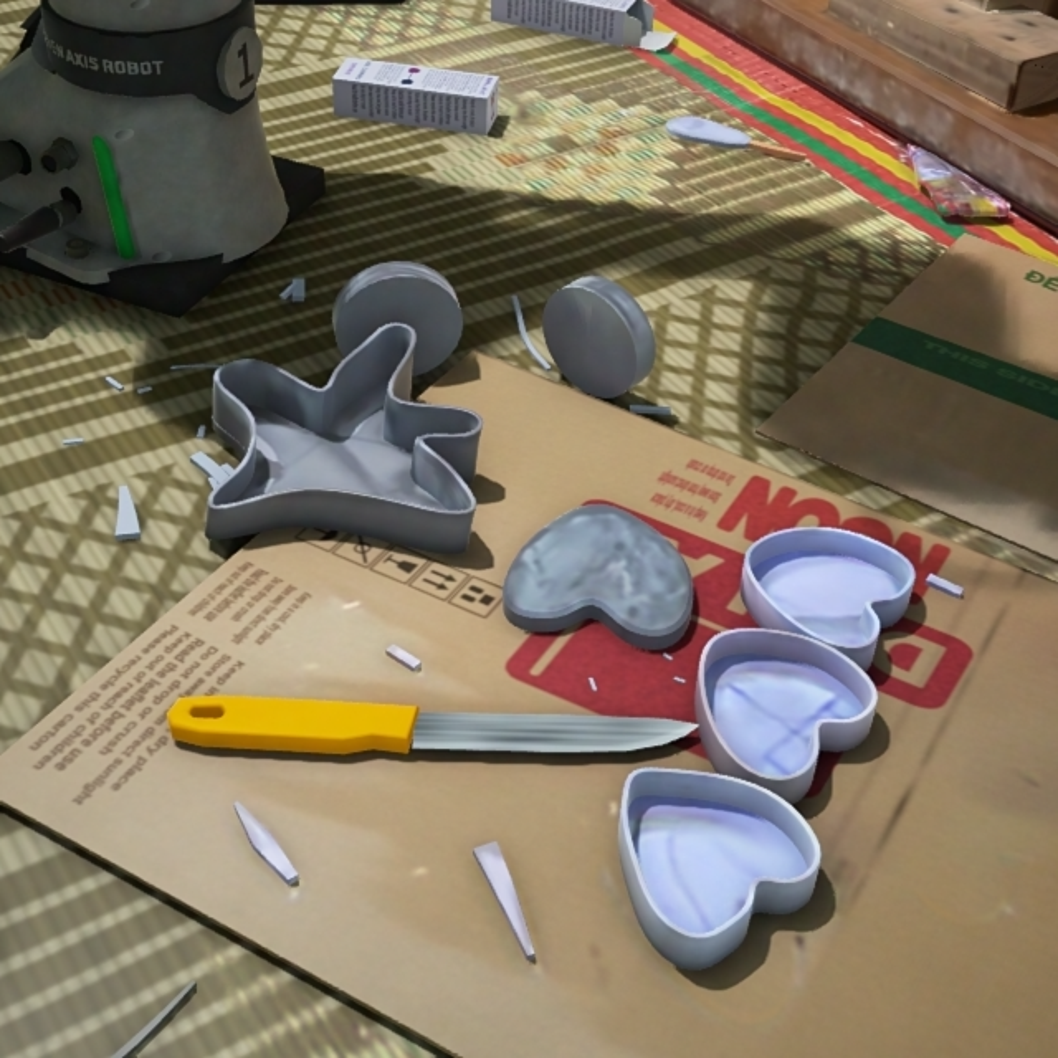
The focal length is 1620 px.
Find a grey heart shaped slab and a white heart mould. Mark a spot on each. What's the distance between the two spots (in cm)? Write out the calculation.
Grey heart shaped slab: pixel (586, 561), depth ≈ 76.8 cm
White heart mould: pixel (799, 586), depth ≈ 76.9 cm
Difference in the image plane ≈ 10.2 cm
Depth difference = 76.9 − 76.8 = 0.1 cm
Total distance = √(difference in the image plane² + depth difference²) = √(10.2² + 0.1²) = 10.2 cm
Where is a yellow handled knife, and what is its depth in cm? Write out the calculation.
Pixel: (215, 724)
Opposite edges: (167, 718), (661, 744)
Size in the image = √((661 − 167)² + (744 − 718)²) = 495 px
Physical size ≈ 20.8 cm
Distance = focal length × physical size ÷ size in the image = 1620 × 20.8 ÷ 495 = 68.1 cm
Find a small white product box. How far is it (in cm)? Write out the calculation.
Pixel: (478, 111)
Opposite edges: (332, 85), (497, 106)
Size in the image = √((497 − 332)² + (106 − 85)²) = 166 px
Physical size ≈ 11.6 cm
Distance = focal length × physical size ÷ size in the image = 1620 × 11.6 ÷ 166 = 113.2 cm
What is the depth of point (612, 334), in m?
0.863
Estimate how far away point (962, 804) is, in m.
0.676
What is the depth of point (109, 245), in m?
0.958
